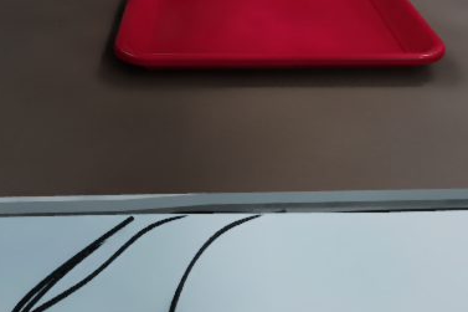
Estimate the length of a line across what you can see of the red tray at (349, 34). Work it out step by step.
Physical span ≈ 33.8 cm
Edge pixels: (121, 18), (424, 18)
Span in the image = 424 − 121 = 303 px
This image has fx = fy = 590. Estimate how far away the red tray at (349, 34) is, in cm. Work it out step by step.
Depth = focal length × physical span / span in the image = 590 × 33.8 / 303 = 65.8 cm
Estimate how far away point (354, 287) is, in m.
0.370
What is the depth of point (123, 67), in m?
0.596
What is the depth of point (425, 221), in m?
0.426
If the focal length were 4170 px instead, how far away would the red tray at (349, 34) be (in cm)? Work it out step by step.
Depth = focal length × physical span / span in the image = 4170 × 33.8 / 303 = 465.2 cm
